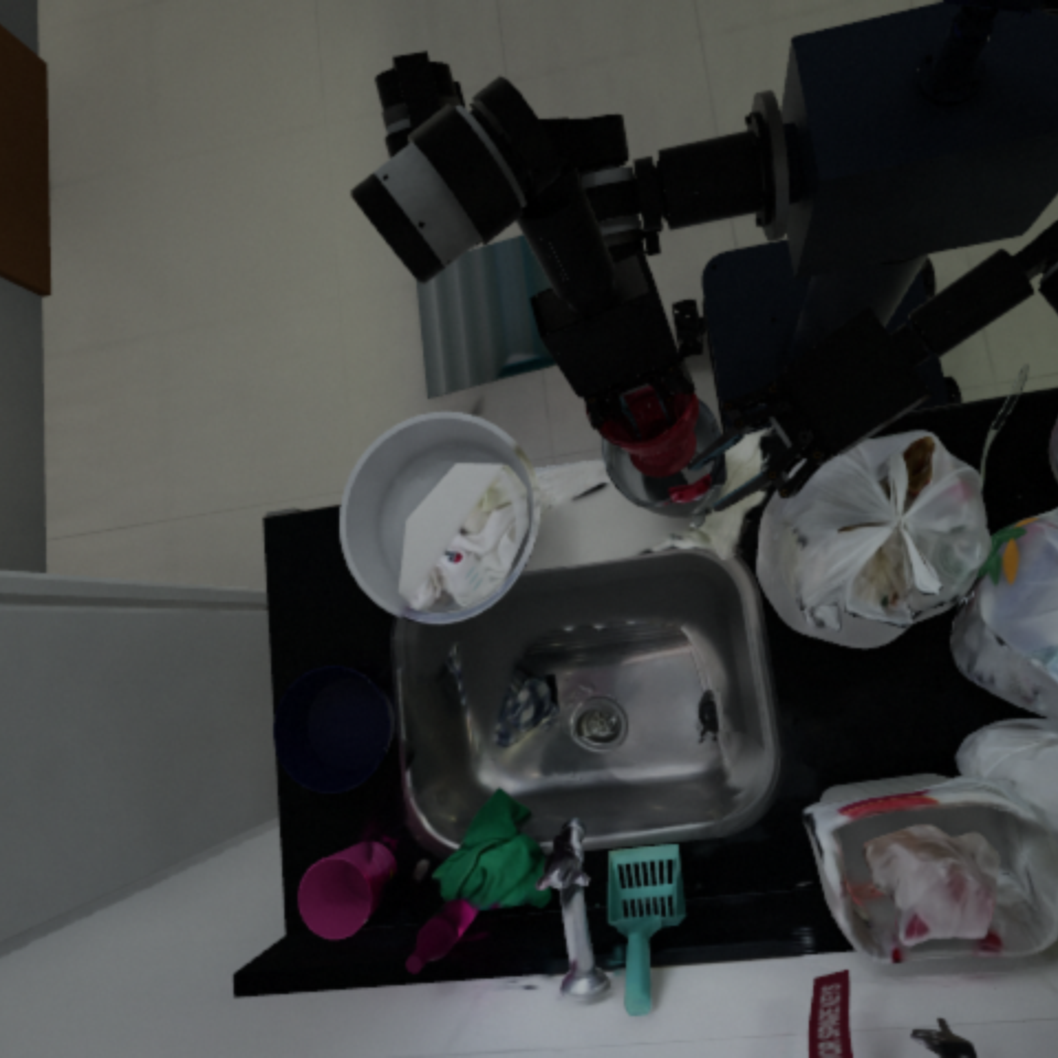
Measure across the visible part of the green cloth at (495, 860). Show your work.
True size ≈ 13.6 cm
Edge pixels: (464, 837), (549, 899)
Size in the image = √((549 − 464)² + (899 − 837)²) = 105 px
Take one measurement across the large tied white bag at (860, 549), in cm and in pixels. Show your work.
True size ≈ 25.5 cm
Edge pixels: (769, 600), (980, 483)
Size in the image = √((980 − 769)² + (600 − 483)²) = 241 px
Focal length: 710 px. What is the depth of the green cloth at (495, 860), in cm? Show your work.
Depth = focal length × true size ÷ size in the image = 710 × 13.6 ÷ 105 = 92.0 cm
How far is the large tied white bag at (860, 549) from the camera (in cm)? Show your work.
Depth = focal length × true size ÷ size in the image = 710 × 25.5 ÷ 241 = 75.1 cm
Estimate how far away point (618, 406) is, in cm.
63.8
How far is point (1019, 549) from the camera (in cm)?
77.4
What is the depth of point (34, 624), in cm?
123.3
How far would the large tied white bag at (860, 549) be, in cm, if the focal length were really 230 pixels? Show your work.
Depth = focal length × true size ÷ size in the image = 230 × 25.5 ÷ 241 = 24.3 cm
